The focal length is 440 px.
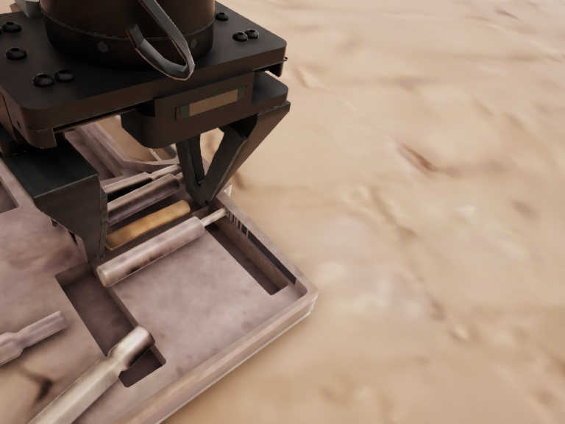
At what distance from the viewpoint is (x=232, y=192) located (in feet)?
0.925

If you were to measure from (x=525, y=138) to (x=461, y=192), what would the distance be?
12.1 centimetres

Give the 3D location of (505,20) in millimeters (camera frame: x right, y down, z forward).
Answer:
(317, -271, 623)

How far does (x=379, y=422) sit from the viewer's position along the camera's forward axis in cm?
19.0

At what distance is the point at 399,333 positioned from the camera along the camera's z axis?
22.4 cm

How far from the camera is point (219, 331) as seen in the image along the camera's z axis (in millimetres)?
194

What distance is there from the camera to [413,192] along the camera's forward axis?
1.014 ft

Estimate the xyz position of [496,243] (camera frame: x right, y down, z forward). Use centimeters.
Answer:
(13.9, 2.0, 28.4)

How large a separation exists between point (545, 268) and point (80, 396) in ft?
0.870

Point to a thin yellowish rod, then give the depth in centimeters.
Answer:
[111, 244], 21.2 centimeters

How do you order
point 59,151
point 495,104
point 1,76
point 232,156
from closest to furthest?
point 1,76, point 59,151, point 232,156, point 495,104

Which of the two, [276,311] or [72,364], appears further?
[276,311]

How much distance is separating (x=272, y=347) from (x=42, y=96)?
14.3 centimetres

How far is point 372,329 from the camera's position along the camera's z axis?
22.3 cm

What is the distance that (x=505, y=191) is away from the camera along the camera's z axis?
326mm

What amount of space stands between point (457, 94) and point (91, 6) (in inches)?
15.13

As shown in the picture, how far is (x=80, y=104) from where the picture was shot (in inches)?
4.94

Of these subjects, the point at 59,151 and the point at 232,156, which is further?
the point at 232,156
